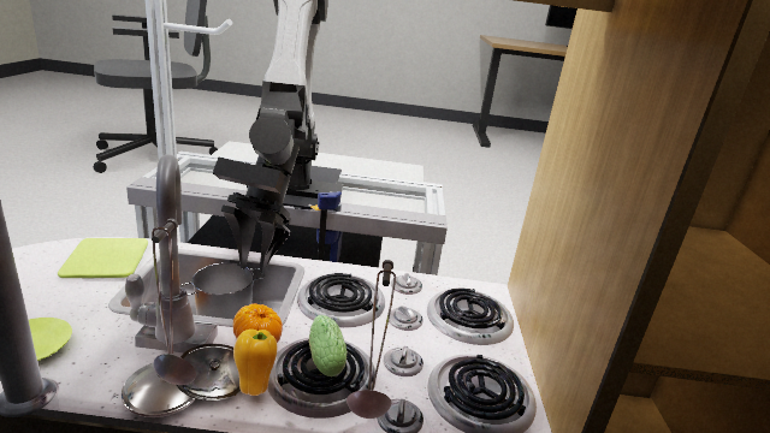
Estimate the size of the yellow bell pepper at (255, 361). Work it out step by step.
Actual span ≈ 7.2 cm
Edges: (255, 329), (255, 395)
Span in the image = 395 − 329 = 66 px
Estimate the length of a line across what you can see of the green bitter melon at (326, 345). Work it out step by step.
Actual span ≈ 4.5 cm
Edges: (309, 345), (346, 345)
Span in the image = 346 − 309 = 37 px
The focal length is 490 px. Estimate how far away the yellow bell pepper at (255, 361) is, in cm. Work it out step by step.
Distance = focal length × actual span / span in the image = 490 × 7.2 / 66 = 53.5 cm
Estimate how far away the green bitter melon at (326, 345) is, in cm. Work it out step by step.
Distance = focal length × actual span / span in the image = 490 × 4.5 / 37 = 59.6 cm
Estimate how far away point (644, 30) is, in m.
0.464
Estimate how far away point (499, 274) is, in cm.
194.3
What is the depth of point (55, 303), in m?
0.674
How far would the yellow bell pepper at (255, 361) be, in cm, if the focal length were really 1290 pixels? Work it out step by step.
Distance = focal length × actual span / span in the image = 1290 × 7.2 / 66 = 140.7 cm
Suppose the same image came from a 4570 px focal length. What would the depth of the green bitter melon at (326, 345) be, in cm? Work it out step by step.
Distance = focal length × actual span / span in the image = 4570 × 4.5 / 37 = 555.8 cm
